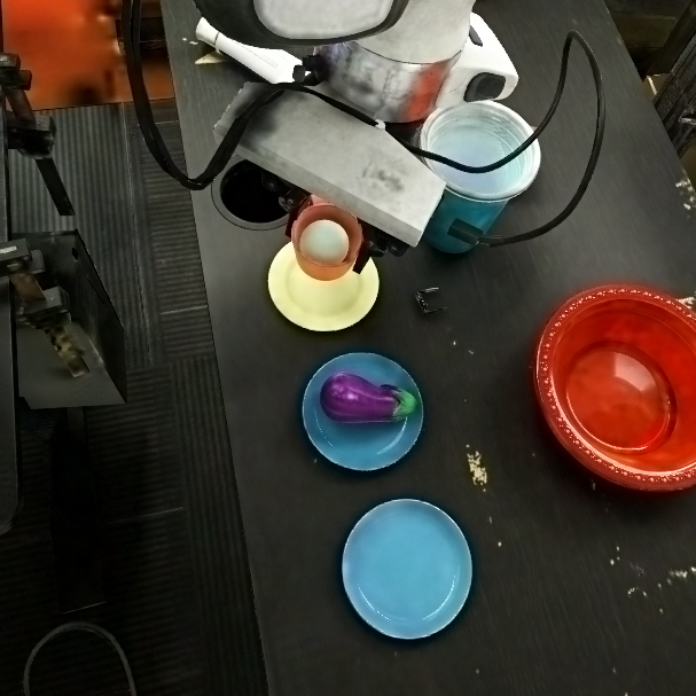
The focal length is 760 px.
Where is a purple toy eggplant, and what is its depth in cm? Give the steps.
Pixel: (382, 401)
Edge pixels: (319, 397), (413, 397)
Apparent size = 413 - 319 = 94 px
Actual size ≈ 7.6 cm
Depth = focal length · actual size / apparent size = 760 · 7.6 / 94 = 61.4 cm
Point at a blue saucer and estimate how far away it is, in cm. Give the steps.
Pixel: (383, 585)
Edge pixels: (407, 498), (407, 639)
Apparent size = 639 - 498 = 141 px
Actual size ≈ 9.9 cm
Depth = focal length · actual size / apparent size = 760 · 9.9 / 141 = 53.4 cm
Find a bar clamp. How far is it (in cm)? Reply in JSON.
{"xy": [0, 65], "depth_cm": 65.6}
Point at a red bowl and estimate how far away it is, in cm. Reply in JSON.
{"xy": [653, 381], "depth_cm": 67.3}
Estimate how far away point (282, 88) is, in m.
0.436
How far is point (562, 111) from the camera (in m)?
0.801
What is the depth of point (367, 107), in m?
0.452
